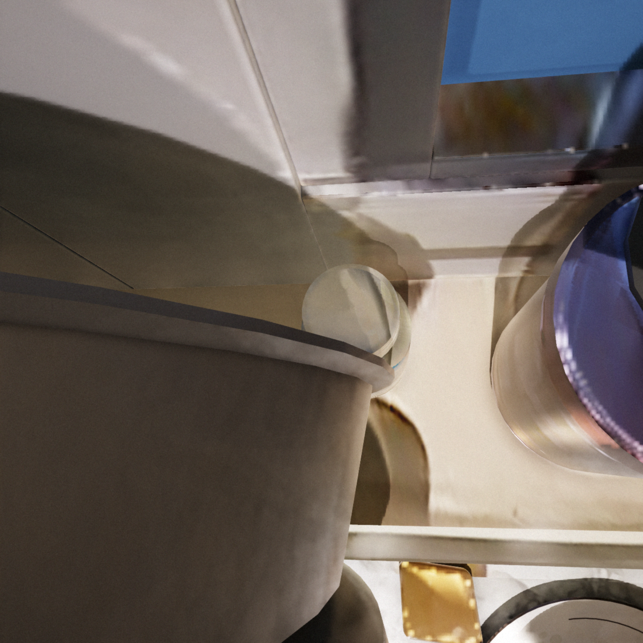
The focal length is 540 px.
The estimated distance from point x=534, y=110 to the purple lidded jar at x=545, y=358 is seven centimetres.
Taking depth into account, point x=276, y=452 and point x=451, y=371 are sixteen centimetres apart.
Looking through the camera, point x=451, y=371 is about twenty-four centimetres away.
